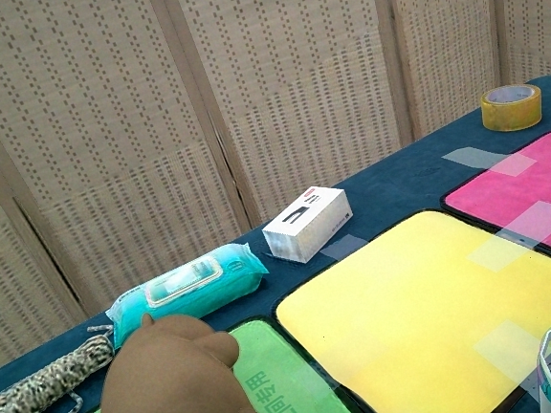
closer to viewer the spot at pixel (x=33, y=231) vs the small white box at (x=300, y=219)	small white box at (x=300, y=219)
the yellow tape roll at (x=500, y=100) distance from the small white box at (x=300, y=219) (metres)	0.489
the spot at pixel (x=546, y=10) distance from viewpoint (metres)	1.340
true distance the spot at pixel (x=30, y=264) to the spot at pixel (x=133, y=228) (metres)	0.233
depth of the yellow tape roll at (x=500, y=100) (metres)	0.907
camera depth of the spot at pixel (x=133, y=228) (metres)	1.221
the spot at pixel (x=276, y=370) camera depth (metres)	0.532
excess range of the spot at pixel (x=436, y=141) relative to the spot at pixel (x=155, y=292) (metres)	0.244
